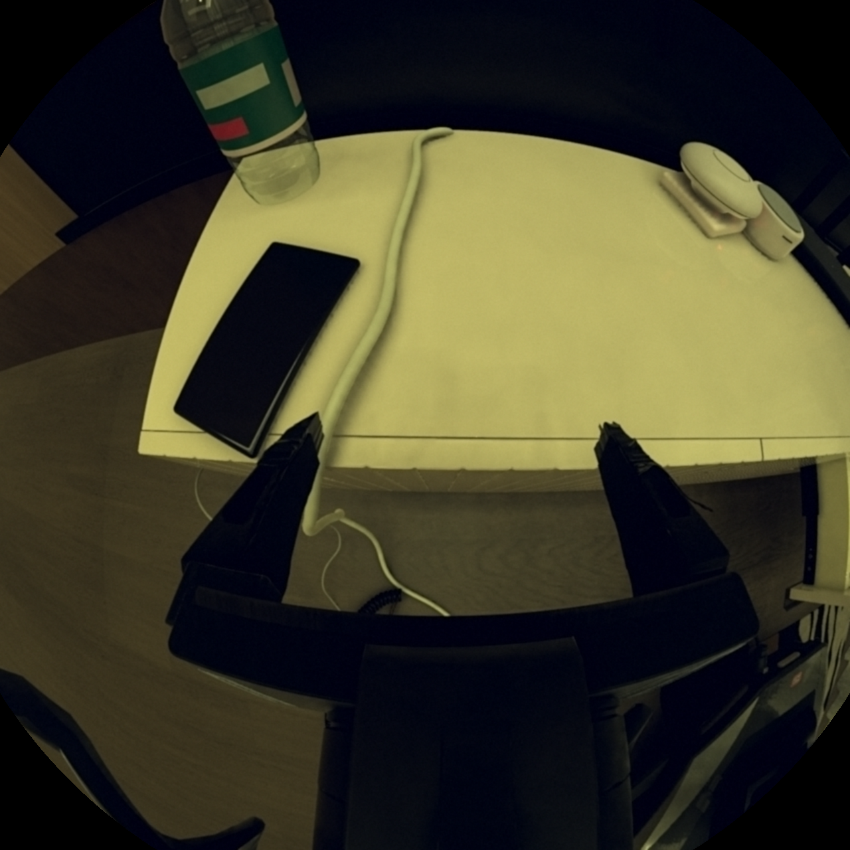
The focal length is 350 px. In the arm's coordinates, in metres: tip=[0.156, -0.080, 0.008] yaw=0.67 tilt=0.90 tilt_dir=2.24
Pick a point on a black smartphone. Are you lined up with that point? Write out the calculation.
Black smartphone: at (243, 390)
Spot straight below the gripper: (453, 450)
Error right in the picture ≈ -0.120 m
Error up in the picture ≈ 0.032 m
Picture right, in the arm's axes = (cos(yaw), sin(yaw)) = (cos(0.67), sin(0.67)) = (0.784, 0.621)
Picture up, in the arm's axes = (-sin(yaw), cos(yaw)) = (-0.621, 0.784)
Move = error right * picture right + error up * picture up = -0.120 * (0.784, 0.621) + 0.032 * (-0.621, 0.784) = (-0.114, -0.049) m
Target = tip + move = (0.156, -0.080) + (-0.114, -0.049) = (0.042, -0.129) m
Length of the move = sqrt((-0.114)^2 + (-0.049)^2) = 0.124 m
Lined up (within 0.02 m)? 0.124 >= 0.02, so no
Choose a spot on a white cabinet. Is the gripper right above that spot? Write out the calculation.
White cabinet: at (388, 466)
Spot straight below the gripper: (453, 450)
Error right in the picture ≈ -0.034 m
Error up in the picture ≈ -0.009 m
Picture right, in the arm's axes = (cos(yaw), sin(yaw)) = (cos(0.67), sin(0.67)) = (0.784, 0.621)
Picture up, in the arm's axes = (-sin(yaw), cos(yaw)) = (-0.621, 0.784)
Move = error right * picture right + error up * picture up = -0.034 * (0.784, 0.621) + (-0.009) * (-0.621, 0.784) = (-0.021, -0.028) m
Target = tip + move = (0.156, -0.080) + (-0.021, -0.028) = (0.135, -0.108) m
Length of the move = sqrt((-0.021)^2 + (-0.028)^2) = 0.035 m
Lined up (within 0.02 m)? 0.035 >= 0.02, so no
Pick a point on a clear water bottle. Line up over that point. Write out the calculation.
Clear water bottle: at (238, 85)
Spot straight below the gripper: (453, 450)
Error right in the picture ≈ -0.124 m
Error up in the picture ≈ 0.194 m
Picture right, in the arm's axes = (cos(yaw), sin(yaw)) = (cos(0.67), sin(0.67)) = (0.784, 0.621)
Picture up, in the arm's axes = (-sin(yaw), cos(yaw)) = (-0.621, 0.784)
Move = error right * picture right + error up * picture up = -0.124 * (0.784, 0.621) + 0.194 * (-0.621, 0.784) = (-0.218, 0.075) m
Target = tip + move = (0.156, -0.080) + (-0.218, 0.075) = (-0.062, -0.005) m
Length of the move = sqrt((-0.218)^2 + 0.075^2) = 0.231 m
Lined up to begin with (within 0.02 m)? 0.231 >= 0.02, so no
